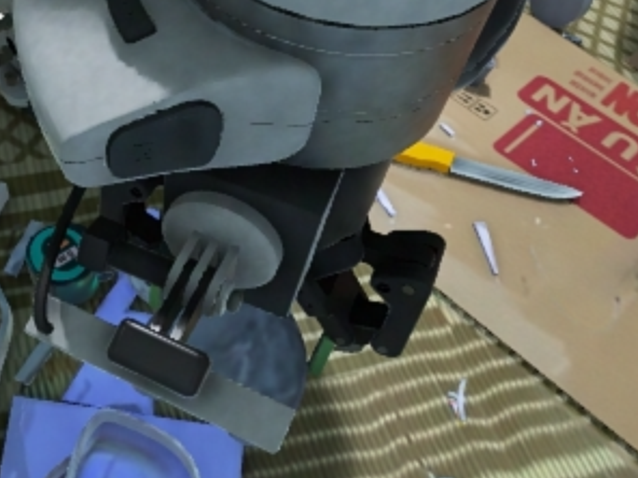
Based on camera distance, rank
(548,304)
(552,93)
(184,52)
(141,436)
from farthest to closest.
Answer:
1. (552,93)
2. (548,304)
3. (141,436)
4. (184,52)

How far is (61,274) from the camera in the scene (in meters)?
0.48

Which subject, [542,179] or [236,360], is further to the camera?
[542,179]

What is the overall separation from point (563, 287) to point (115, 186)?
45.0 cm

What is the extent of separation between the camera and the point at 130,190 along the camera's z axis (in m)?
0.28

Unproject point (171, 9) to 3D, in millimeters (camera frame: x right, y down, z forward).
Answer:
(-39, -59, 179)

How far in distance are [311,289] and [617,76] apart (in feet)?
2.09

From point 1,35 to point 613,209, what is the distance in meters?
0.58

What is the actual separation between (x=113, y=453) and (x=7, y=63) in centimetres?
42.1

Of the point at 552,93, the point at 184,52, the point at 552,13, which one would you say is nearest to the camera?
the point at 184,52

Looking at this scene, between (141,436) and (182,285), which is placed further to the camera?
(141,436)

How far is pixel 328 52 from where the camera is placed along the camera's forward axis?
16.9 centimetres

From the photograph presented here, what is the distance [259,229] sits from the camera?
0.670 feet

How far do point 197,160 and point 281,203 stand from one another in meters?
0.03

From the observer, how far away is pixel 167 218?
0.694 feet

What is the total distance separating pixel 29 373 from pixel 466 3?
40.9 cm

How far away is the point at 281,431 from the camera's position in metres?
0.18

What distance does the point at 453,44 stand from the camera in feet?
0.60

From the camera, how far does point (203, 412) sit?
7.27 inches

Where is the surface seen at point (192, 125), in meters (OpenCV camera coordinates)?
(-0.033, -0.029, 0.176)

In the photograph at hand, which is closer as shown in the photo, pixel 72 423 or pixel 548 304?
pixel 72 423

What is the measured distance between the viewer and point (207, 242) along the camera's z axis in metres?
0.21

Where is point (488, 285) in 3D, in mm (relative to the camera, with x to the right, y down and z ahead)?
(135, 41, 606)
